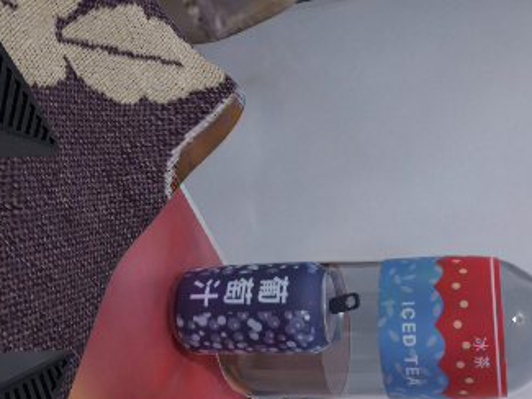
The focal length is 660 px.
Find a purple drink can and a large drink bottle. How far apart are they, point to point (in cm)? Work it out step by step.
Purple drink can: pixel (284, 306), depth: about 43.6 cm
Large drink bottle: pixel (498, 319), depth: about 45.6 cm
Difference across the image: about 14.9 cm
Depth difference = 45.6 - 43.6 = 2.0 cm
Total distance = sqrt(difference across the image^2 + depth difference^2) = sqrt(14.9^2 + 2.0^2) = 15.0 cm
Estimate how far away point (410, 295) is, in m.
0.480
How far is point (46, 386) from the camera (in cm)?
18.1
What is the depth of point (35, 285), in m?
0.321
